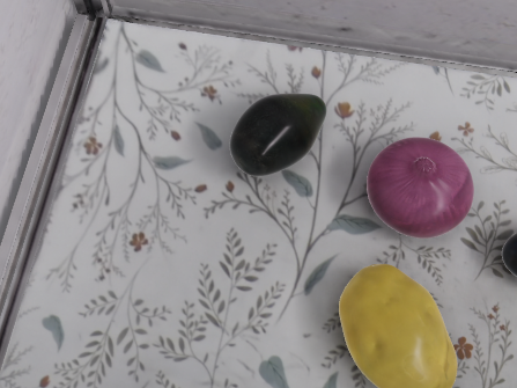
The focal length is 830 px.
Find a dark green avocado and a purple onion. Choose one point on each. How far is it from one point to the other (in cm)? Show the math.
Dark green avocado: at (267, 140), depth ≈ 62.9 cm
Purple onion: at (427, 170), depth ≈ 59.1 cm
Offset in the image plane ≈ 11.0 cm
Depth offset = 62.9 − 59.1 = 3.8 cm
Total distance = √(offset in the image plane² + depth offset²) = √(11.0² + 3.8²) = 11.6 cm
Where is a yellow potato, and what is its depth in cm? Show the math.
Position in the image: (419, 366)
Edges: (350, 353), (441, 317)
Span in the image = √((441 − 350)² + (353 − 317)²) = 98 px
True span ≈ 6.7 cm
Distance from the camera = focal length × true span / span in the image = 830 × 6.7 / 98 = 56.7 cm
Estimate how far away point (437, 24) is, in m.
0.76
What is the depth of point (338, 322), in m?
0.61
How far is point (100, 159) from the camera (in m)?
0.70
